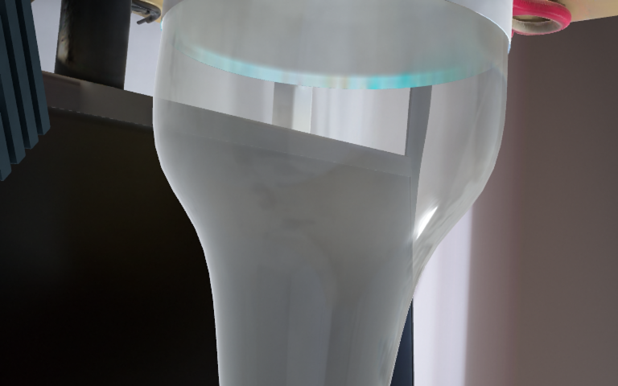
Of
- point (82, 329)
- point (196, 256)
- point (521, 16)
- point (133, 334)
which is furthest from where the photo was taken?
point (521, 16)

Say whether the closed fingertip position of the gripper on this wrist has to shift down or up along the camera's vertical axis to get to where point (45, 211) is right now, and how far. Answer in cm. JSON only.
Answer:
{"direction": "down", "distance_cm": 2.9}

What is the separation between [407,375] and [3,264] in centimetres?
31.5

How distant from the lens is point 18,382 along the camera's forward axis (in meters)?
0.285

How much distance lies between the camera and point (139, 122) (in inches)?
13.35

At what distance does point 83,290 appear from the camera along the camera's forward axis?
0.311 m

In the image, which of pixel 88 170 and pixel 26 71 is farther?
pixel 88 170

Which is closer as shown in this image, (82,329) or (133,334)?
(82,329)

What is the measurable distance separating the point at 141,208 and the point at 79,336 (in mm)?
66

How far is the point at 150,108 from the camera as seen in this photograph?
34.4 centimetres

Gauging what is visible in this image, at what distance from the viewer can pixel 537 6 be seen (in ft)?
1.451

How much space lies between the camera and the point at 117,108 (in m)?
0.330

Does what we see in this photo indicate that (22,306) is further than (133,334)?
No

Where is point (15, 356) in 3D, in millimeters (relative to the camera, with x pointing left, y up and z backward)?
(120, -67, -285)

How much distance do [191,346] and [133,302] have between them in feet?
0.142

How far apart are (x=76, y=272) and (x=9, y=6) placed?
0.805 ft

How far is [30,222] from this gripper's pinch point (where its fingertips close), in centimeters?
23.1

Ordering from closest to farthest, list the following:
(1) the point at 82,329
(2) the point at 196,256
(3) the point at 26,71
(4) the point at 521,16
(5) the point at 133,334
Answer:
(3) the point at 26,71 → (1) the point at 82,329 → (5) the point at 133,334 → (2) the point at 196,256 → (4) the point at 521,16

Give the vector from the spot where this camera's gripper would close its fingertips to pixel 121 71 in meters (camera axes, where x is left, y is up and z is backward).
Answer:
(0.097, 0.040, -0.251)

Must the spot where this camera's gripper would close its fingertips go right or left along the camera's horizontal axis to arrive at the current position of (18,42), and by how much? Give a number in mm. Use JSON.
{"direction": "left", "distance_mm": 38}

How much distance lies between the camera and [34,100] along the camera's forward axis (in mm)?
89

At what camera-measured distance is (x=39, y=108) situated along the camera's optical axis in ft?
0.294

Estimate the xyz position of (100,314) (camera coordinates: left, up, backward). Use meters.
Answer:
(0.095, -0.055, -0.316)

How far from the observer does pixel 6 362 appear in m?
0.282

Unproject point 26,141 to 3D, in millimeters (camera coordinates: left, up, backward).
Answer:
(35, 6, -87)

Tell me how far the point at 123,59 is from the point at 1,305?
0.446 feet

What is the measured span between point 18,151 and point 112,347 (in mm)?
254
